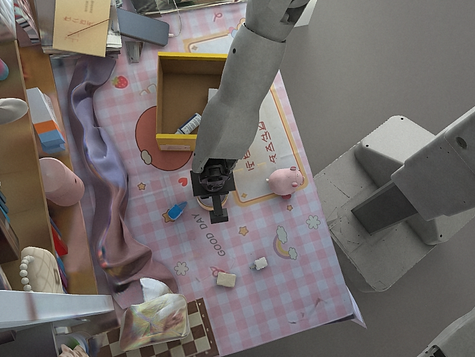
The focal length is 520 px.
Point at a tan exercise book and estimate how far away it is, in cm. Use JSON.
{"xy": [79, 17], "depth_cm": 138.6}
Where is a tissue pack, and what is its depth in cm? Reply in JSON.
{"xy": [166, 305], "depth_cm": 120.1}
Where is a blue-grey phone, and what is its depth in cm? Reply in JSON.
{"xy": [158, 32], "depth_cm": 147.9}
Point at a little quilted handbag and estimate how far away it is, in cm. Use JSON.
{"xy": [49, 276], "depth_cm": 92.8}
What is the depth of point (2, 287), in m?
0.940
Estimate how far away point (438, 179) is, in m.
1.254
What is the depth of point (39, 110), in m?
1.276
